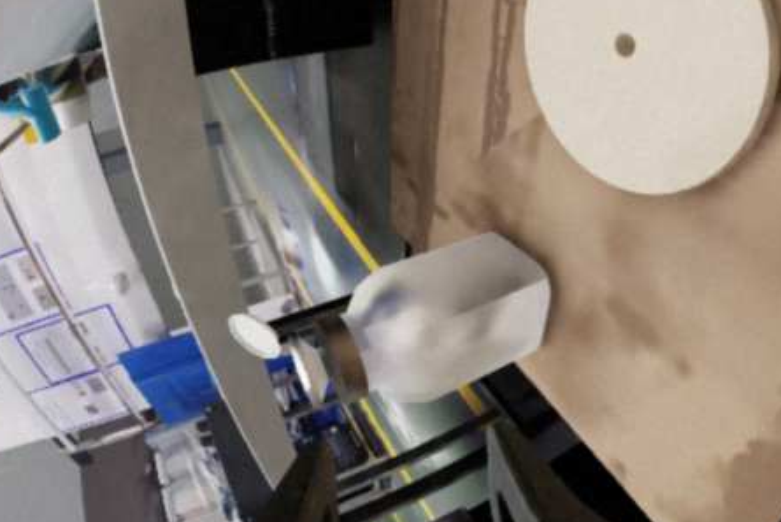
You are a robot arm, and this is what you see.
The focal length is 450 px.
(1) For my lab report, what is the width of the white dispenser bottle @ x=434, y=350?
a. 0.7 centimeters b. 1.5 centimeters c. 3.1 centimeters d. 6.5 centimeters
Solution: d
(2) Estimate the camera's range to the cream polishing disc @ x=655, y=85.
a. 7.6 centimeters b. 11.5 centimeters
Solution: b
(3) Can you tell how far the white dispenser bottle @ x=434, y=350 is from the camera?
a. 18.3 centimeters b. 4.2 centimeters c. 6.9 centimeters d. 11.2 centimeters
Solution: a
